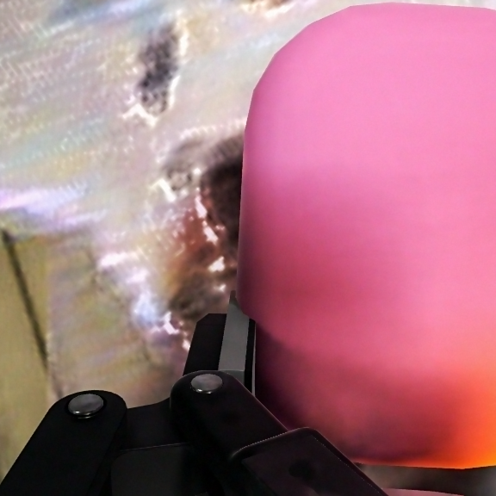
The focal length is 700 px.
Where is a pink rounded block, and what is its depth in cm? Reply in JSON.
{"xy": [478, 244], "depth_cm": 13.9}
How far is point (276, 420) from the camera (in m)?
0.106
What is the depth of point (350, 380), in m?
0.138
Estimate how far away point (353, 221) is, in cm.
13.9
